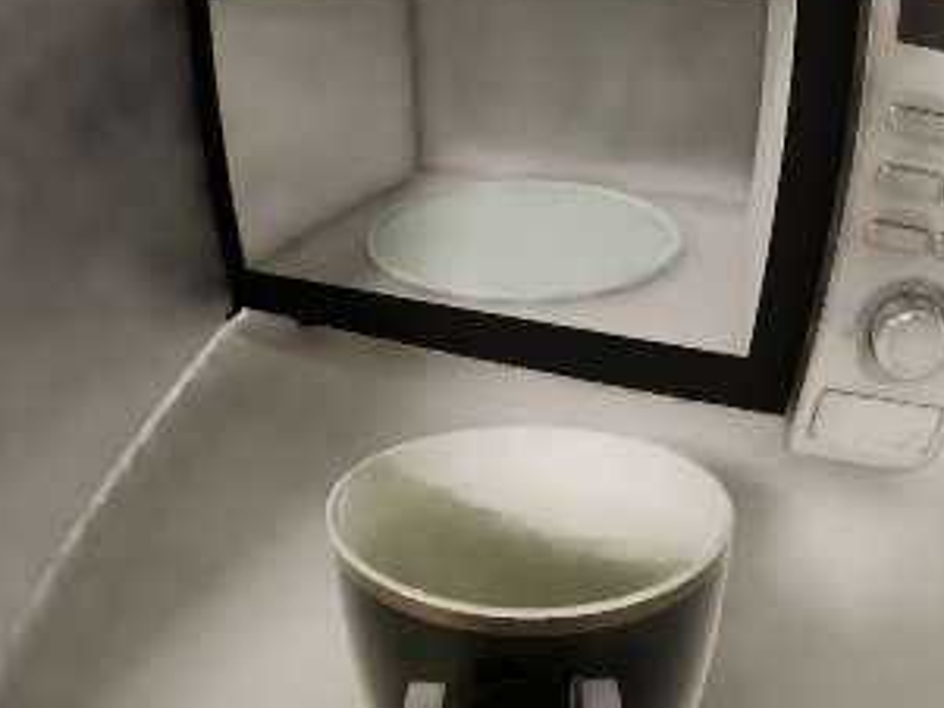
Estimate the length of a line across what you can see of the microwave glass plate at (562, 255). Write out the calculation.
Real size ≈ 20.4 cm
Opposite edges: (367, 239), (682, 239)
Apparent size = 682 − 367 = 315 px
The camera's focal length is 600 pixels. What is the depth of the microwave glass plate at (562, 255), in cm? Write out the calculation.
Distance = focal length × real size / apparent size = 600 × 20.4 / 315 = 38.9 cm
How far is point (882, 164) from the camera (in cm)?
18.5
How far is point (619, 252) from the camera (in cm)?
36.0
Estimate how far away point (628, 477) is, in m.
0.160
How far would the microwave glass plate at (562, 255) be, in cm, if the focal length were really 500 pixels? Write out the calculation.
Distance = focal length × real size / apparent size = 500 × 20.4 / 315 = 32.4 cm
